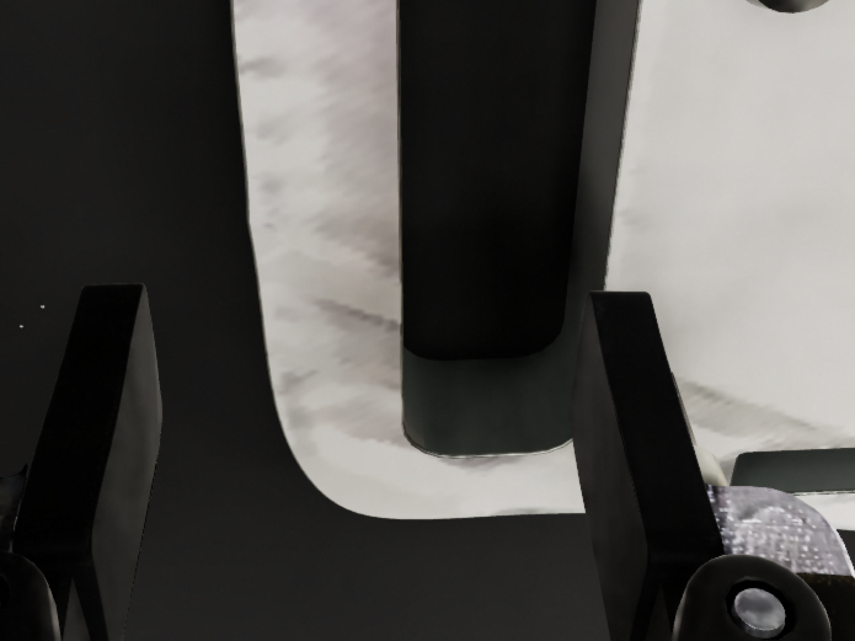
Exercise: find the lateral displacement from the fingertips to the spot at (x=621, y=105). 0.032 m to the right
Along the approach direction, how far must the gripper still advance to reach the spot at (x=621, y=105)? Around 0.021 m
